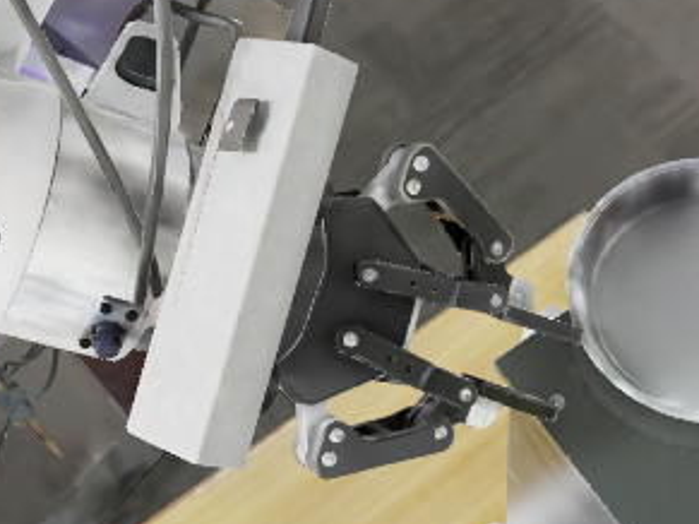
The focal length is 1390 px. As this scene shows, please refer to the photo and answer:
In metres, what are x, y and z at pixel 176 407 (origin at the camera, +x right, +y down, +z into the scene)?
(-0.053, 0.045, 0.425)

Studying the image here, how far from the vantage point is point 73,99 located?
0.42 meters

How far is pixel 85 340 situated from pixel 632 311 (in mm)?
272

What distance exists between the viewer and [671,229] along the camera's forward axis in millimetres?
648

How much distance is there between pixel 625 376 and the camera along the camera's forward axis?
621 mm

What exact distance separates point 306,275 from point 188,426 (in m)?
0.09

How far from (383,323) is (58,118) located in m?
0.15

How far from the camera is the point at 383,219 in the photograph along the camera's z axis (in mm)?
527

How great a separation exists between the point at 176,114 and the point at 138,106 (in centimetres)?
1.6

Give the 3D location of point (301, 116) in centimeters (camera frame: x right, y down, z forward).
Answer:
(-1.4, -4.3, 41.7)

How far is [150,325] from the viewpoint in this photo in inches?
18.69

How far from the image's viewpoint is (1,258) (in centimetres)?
44.8

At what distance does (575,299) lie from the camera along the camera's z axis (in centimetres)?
61.4

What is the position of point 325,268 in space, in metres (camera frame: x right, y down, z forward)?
(-0.009, 0.002, 0.496)

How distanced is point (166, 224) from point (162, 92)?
5.5cm

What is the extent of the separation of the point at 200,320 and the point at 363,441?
4.99 inches

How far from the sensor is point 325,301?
521 mm

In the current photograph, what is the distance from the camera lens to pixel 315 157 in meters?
0.42
